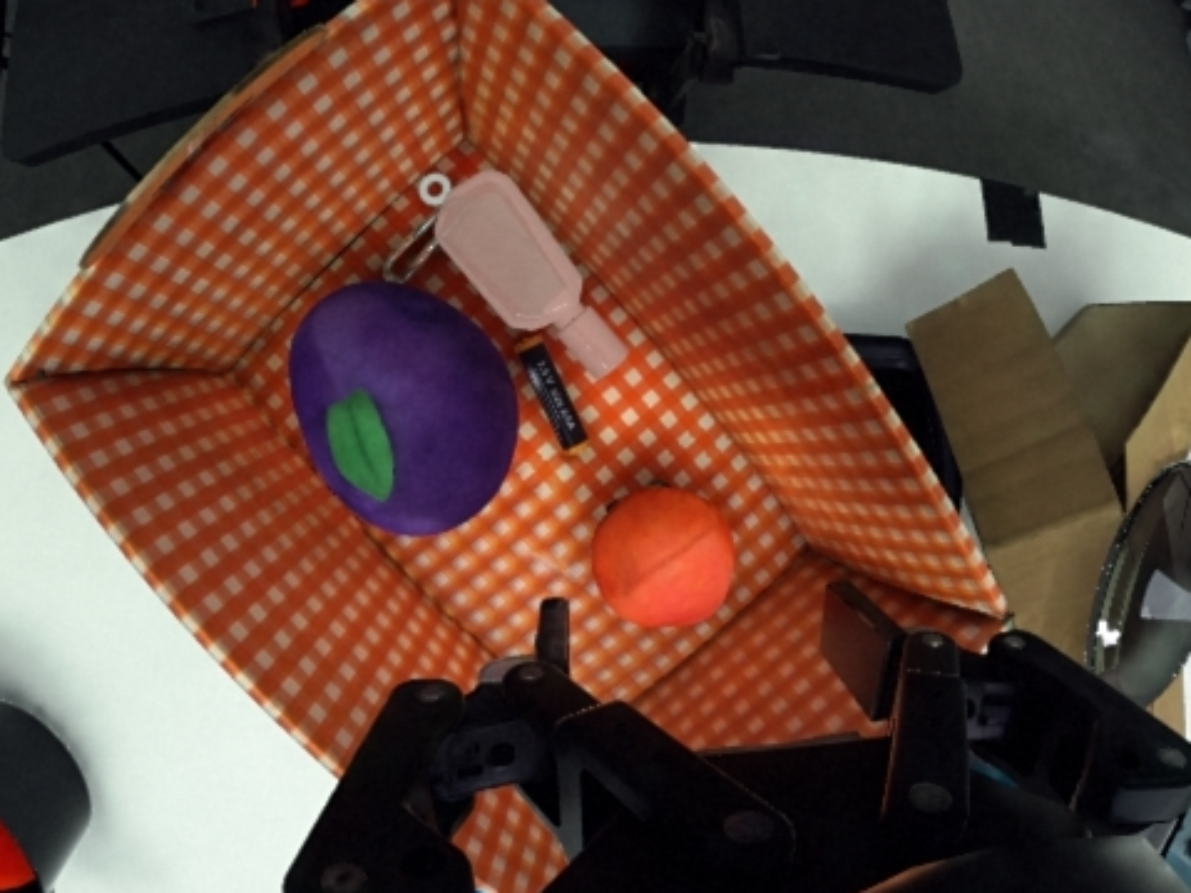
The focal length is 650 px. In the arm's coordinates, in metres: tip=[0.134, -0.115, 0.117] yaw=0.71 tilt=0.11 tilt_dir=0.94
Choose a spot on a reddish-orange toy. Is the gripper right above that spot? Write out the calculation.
Reddish-orange toy: at (677, 538)
Going straight down, the gripper lands at: (666, 577)
Offset right in the image ≈ 0.004 m
Offset up in the image ≈ 0.011 m
Image right, in the arm's axes = (cos(yaw), sin(yaw)) = (cos(0.71), sin(0.71)) = (0.758, 0.652)
Image up, in the arm's axes = (-sin(yaw), cos(yaw)) = (-0.652, 0.758)
Move = offset right · image right + offset up · image up = 0.004 · (0.758, 0.652) + 0.011 · (-0.652, 0.758) = (-0.004, 0.011) m
New position = tip + move = (0.134, -0.115) + (-0.004, 0.011) = (0.130, -0.104) m
Length of the move = √((-0.004)² + 0.011²) = 0.012 m
Lined up (within 0.02 m)? 0.012 < 0.02, so yes
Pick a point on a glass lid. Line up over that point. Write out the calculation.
Glass lid: at (1182, 541)
Going straight down, the gripper lands at: (666, 577)
Offset right in the image ≈ 0.211 m
Offset up in the image ≈ 0.002 m
Image right, in the arm's axes = (cos(yaw), sin(yaw)) = (cos(0.71), sin(0.71)) = (0.758, 0.652)
Image up, in the arm's axes = (-sin(yaw), cos(yaw)) = (-0.652, 0.758)
Move = offset right · image right + offset up · image up = 0.211 · (0.758, 0.652) + 0.002 · (-0.652, 0.758) = (0.159, 0.139) m
New position = tip + move = (0.134, -0.115) + (0.159, 0.139) = (0.293, 0.024) m
Length of the move = √(0.159² + 0.139²) = 0.211 m
Already lined up (within 0.02 m)? 0.211 ≥ 0.02, so no
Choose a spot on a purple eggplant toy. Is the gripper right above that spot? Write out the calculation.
Purple eggplant toy: at (411, 444)
Going straight down, the gripper lands at: (666, 577)
Offset right in the image ≈ -0.072 m
Offset up in the image ≈ 0.048 m
Image right, in the arm's axes = (cos(yaw), sin(yaw)) = (cos(0.71), sin(0.71)) = (0.758, 0.652)
Image up, in the arm's axes = (-sin(yaw), cos(yaw)) = (-0.652, 0.758)
Move = offset right · image right + offset up · image up = -0.072 · (0.758, 0.652) + 0.048 · (-0.652, 0.758) = (-0.086, -0.011) m
New position = tip + move = (0.134, -0.115) + (-0.086, -0.011) = (0.048, -0.126) m
Length of the move = √((-0.086)² + (-0.011)²) = 0.087 m
Lined up (within 0.02 m)? 0.087 ≥ 0.02, so no
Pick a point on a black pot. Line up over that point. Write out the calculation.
Black pot: at (58, 822)
Going straight down, the gripper lands at: (666, 577)
Offset right in the image ≈ -0.306 m
Offset up in the image ≈ -0.142 m
Image right, in the arm's axes = (cos(yaw), sin(yaw)) = (cos(0.71), sin(0.71)) = (0.758, 0.652)
Image up, in the arm's axes = (-sin(yaw), cos(yaw)) = (-0.652, 0.758)
Move = offset right · image right + offset up · image up = -0.306 · (0.758, 0.652) + (-0.142) · (-0.652, 0.758) = (-0.139, -0.307) m
New position = tip + move = (0.134, -0.115) + (-0.139, -0.307) = (-0.005, -0.422) m
Length of the move = √((-0.139)² + (-0.307)²) = 0.337 m
Already lined up (within 0.02 m)? 0.337 ≥ 0.02, so no
